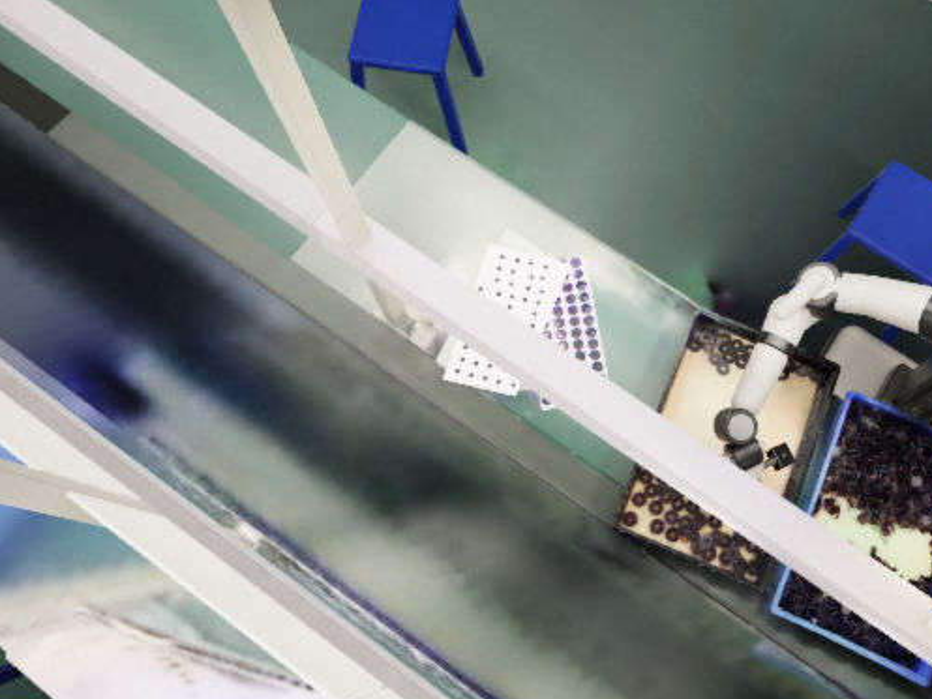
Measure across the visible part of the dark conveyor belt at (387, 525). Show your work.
Physical size ≈ 37.6 cm
Opposite edges: (341, 592), (459, 423)
Apparent size = √((459 − 341)² + (592 − 423)²) = 206 px
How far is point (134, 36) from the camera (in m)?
2.121
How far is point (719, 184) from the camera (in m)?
2.900
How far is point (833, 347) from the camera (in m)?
2.564
